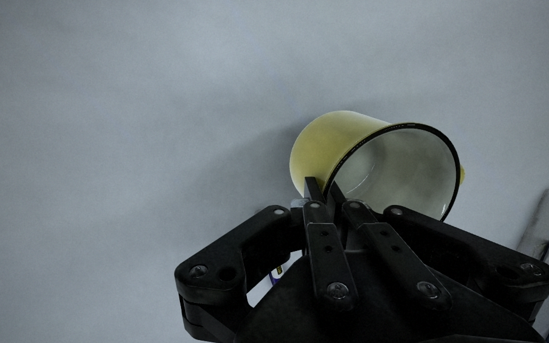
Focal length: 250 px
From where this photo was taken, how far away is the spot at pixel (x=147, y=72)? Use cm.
roughly 21.7 cm
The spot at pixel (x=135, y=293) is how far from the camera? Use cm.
roughly 29.3 cm
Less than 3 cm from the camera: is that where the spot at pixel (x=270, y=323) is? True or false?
false
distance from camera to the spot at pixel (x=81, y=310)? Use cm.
roughly 28.7 cm
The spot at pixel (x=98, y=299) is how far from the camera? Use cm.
roughly 28.7 cm
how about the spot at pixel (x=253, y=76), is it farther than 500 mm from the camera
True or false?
false
